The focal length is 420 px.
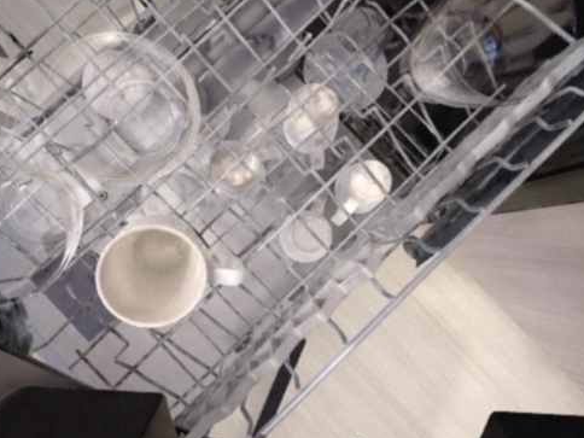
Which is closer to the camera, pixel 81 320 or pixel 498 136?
pixel 498 136

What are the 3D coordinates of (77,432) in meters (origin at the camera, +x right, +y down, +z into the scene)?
(-0.023, 0.023, 0.045)

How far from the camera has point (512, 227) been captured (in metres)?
0.545

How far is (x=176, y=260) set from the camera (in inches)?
14.84

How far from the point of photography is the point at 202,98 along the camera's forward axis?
0.416 metres

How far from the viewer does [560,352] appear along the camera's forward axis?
77.5cm

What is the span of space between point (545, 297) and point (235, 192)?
0.486 m

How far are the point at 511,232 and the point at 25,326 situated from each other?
0.547 metres

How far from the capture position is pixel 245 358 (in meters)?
0.323

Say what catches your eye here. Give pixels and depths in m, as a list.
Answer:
- white cup [140, 286]: 0.346 m
- dishwasher rack [262, 46]: 0.447 m
- clear glass container [110, 105]: 0.345 m

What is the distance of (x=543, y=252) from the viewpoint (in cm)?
53.0

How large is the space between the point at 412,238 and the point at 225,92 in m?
0.267

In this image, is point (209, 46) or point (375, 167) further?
point (375, 167)

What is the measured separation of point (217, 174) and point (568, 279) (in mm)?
470

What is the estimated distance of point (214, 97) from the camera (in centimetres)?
44.3

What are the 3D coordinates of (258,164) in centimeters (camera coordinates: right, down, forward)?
(-4.7, -7.7, 59.9)

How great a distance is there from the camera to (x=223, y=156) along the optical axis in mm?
583

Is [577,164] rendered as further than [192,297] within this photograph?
Yes
